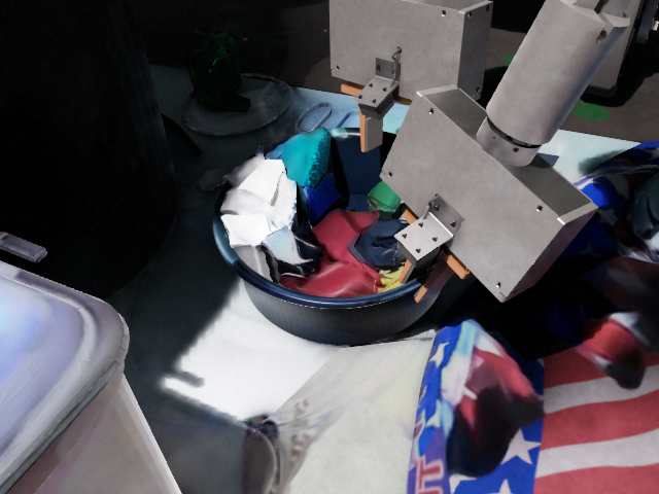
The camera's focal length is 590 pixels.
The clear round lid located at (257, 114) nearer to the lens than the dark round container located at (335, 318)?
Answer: no
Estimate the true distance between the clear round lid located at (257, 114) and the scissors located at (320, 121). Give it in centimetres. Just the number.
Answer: 9.9
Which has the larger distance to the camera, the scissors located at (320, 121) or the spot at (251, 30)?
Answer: spot at (251, 30)
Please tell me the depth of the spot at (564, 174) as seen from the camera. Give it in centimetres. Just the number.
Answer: 71.8
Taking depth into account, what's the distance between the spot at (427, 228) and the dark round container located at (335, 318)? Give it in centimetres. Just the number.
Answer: 13.5
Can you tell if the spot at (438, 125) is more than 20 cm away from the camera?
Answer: yes
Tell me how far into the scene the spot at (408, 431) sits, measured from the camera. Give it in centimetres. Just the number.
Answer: 50.5
